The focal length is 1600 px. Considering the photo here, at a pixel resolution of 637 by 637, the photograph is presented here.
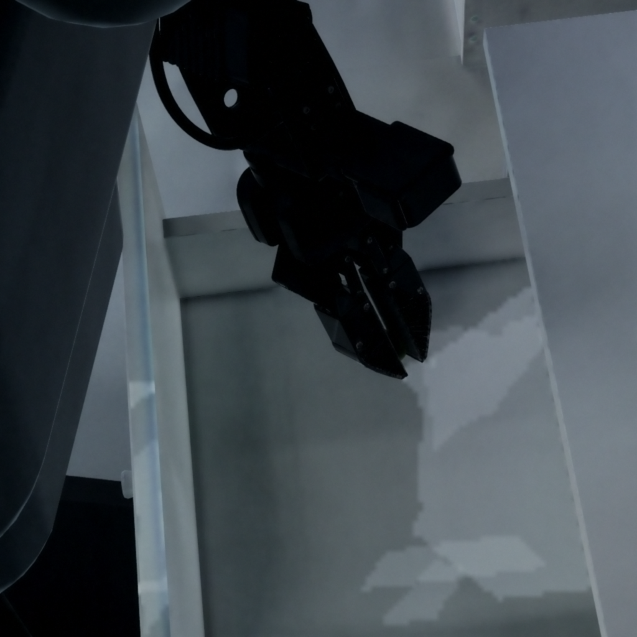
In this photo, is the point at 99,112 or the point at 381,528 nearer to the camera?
the point at 99,112

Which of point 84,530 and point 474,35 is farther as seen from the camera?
point 474,35

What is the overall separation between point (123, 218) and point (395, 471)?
25.8 centimetres

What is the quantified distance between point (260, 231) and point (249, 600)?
0.25 meters

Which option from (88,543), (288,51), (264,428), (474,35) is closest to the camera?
(288,51)

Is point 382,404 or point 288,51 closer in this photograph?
point 288,51

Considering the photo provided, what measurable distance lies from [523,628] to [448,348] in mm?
204

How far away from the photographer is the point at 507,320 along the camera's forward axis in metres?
1.11

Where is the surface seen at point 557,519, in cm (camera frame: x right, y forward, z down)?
(15.5, 104.0, 13.0)

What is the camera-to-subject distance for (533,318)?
3.650ft

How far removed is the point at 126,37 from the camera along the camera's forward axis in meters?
0.42

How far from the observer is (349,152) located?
2.723ft

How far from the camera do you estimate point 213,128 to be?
0.92 m

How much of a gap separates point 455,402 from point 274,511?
14.3 centimetres

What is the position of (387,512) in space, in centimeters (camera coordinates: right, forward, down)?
(4.5, 104.9, 12.7)

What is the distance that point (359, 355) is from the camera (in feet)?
3.18

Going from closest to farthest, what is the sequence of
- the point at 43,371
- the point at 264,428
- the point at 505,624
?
the point at 43,371, the point at 505,624, the point at 264,428

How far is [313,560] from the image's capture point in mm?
1035

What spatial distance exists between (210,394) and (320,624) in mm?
181

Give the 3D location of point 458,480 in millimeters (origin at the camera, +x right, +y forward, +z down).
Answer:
(92, 1057, 107)

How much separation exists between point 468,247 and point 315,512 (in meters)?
0.22

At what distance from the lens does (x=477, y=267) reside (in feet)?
3.72

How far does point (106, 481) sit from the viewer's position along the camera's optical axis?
1404mm
